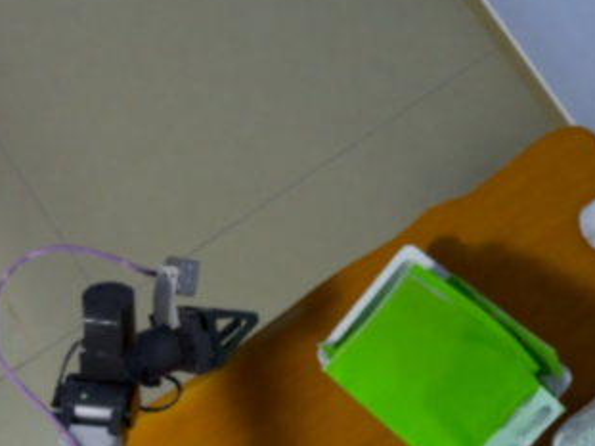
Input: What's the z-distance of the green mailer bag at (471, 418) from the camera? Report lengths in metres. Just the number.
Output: 2.18
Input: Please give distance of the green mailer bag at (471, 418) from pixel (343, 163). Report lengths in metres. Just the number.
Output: 1.01
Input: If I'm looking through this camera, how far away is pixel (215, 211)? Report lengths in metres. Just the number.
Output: 3.13
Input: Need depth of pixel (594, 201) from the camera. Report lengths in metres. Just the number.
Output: 2.29
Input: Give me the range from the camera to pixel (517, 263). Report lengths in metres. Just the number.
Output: 2.32
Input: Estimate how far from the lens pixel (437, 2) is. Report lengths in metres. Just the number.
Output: 3.16
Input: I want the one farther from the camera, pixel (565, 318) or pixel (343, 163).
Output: pixel (343, 163)
